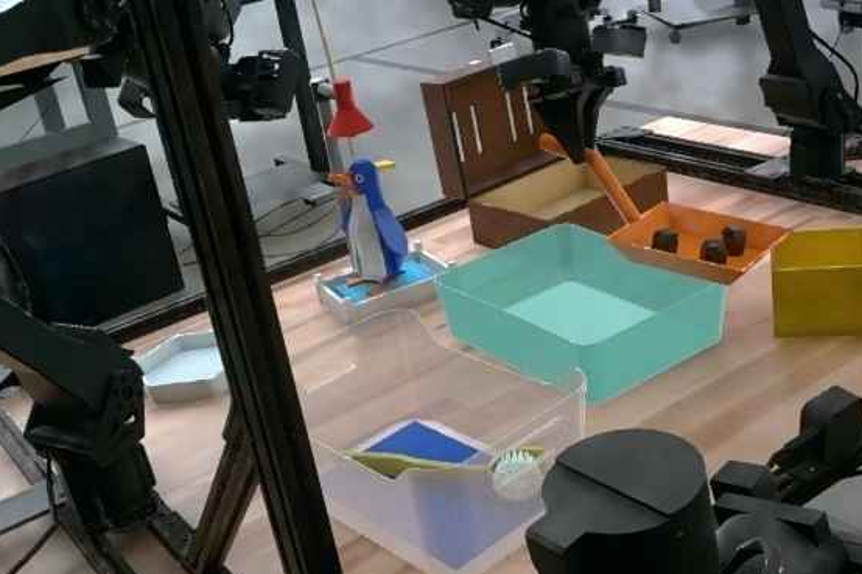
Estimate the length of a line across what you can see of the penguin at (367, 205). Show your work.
True size: about 15.0 cm
Edges: (359, 158), (383, 289)
Apparent size = sqrt((383 - 359)^2 + (289 - 158)^2) = 133 px
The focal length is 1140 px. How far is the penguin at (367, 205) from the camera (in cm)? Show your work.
Distance from the camera = focal length * true size / apparent size = 1140 * 15.0 / 133 = 128.6 cm
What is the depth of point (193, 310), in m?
1.355
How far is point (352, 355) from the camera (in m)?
1.190
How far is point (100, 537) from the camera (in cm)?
91.7
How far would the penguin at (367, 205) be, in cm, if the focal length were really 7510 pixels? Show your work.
Distance from the camera = focal length * true size / apparent size = 7510 * 15.0 / 133 = 847.0 cm
